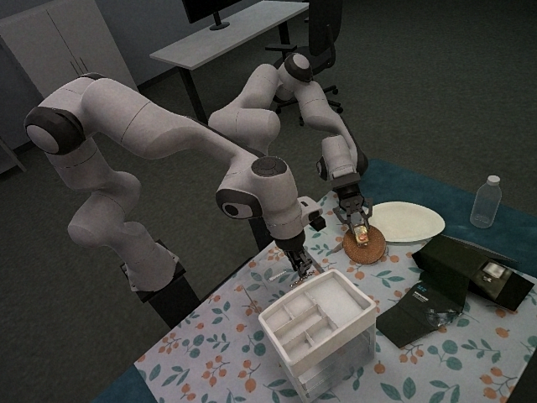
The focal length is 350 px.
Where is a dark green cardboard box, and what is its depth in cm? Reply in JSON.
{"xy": [450, 264], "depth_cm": 93.1}
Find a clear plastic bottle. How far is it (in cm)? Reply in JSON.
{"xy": [489, 205], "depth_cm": 102.8}
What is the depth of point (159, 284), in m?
1.16
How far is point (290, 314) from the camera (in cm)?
78.1
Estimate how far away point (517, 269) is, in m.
0.98
